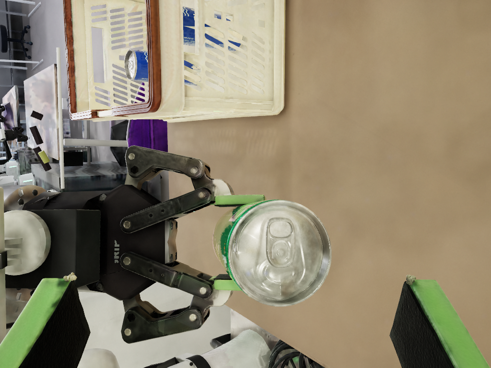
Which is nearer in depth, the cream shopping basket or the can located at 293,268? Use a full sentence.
Comparing how far the cream shopping basket and the can located at 293,268 are from the camera, the nearer is the can.

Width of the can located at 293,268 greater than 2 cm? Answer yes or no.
yes

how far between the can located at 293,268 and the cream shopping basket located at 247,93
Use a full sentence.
The distance from the can located at 293,268 to the cream shopping basket located at 247,93 is 39.0 cm.

